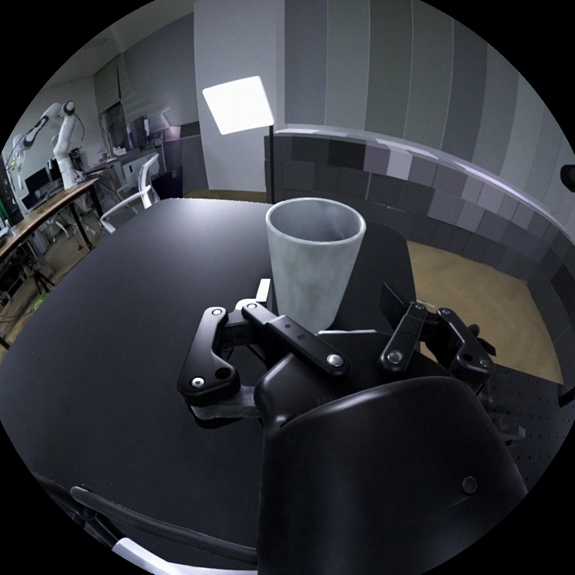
Input: Next, the distance between the mug located at (x=311, y=286) and the point at (x=48, y=320). In centimetres, please. No need to be exact.
Output: 48 cm
Input: How far is it from the point at (x=312, y=258) over to the point at (x=389, y=237)? In centimetres, please. No need to be exact.
Output: 31 cm
Input: How far is the point at (x=121, y=448) to the point at (x=97, y=368)? In centimetres, please. No need to be exact.
Output: 11 cm
